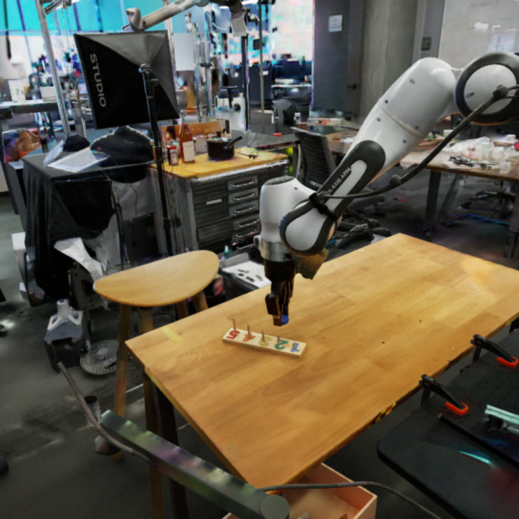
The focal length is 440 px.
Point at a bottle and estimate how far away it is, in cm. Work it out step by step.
Position in the image: (187, 142)
Endpoints: (182, 110), (188, 162)
Size in the image = √((188 - 182)² + (162 - 110)²) = 52 px
True size ≈ 28.0 cm
Depth = focal length × true size / size in the image = 440 × 28.0 / 52 = 236.9 cm
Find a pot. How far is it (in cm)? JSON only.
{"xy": [213, 152], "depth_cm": 252.5}
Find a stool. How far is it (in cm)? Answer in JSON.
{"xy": [201, 269], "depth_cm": 146.7}
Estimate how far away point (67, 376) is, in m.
0.40
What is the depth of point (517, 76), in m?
0.63
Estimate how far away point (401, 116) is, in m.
0.76
